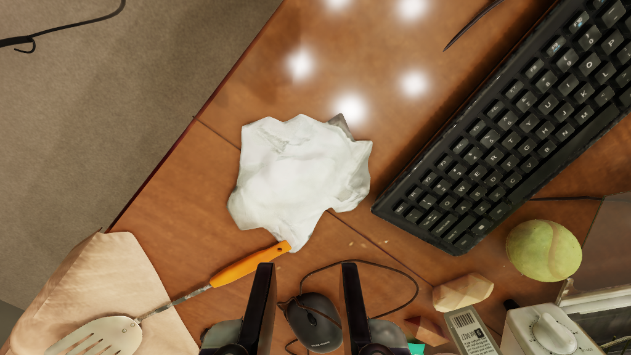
The real-world distance between the white crumpled cloth at (286, 161) and the thin black cable at (385, 267) is approximately 172 millimeters.
The 3D distance between the black keyboard at (501, 121) and the small brown wooden block at (435, 336) comes to 299 millimeters.
How much farther the yellow tennis ball at (529, 252) is than the black keyboard at (501, 121) from the camera: 48 millimeters.
